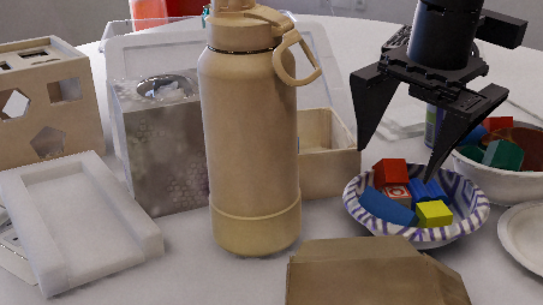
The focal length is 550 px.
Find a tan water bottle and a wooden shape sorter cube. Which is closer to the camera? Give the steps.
Tan water bottle: pixel (238, 112), depth ≈ 48.5 cm
Wooden shape sorter cube: pixel (7, 141), depth ≈ 66.8 cm
Depths: 48.5 < 66.8
Closer: tan water bottle
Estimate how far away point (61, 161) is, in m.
0.68
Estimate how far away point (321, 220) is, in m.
0.61
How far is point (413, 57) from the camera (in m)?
0.51
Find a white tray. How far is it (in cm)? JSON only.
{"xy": [63, 249], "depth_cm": 54.6}
